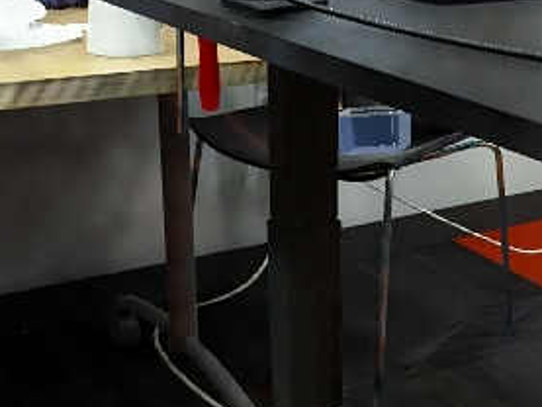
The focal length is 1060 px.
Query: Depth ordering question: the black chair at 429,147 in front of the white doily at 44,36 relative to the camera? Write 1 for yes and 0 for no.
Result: 0
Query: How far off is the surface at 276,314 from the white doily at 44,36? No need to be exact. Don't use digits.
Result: Fifty-three centimetres.
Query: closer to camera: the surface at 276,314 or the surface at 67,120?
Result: The surface at 276,314.
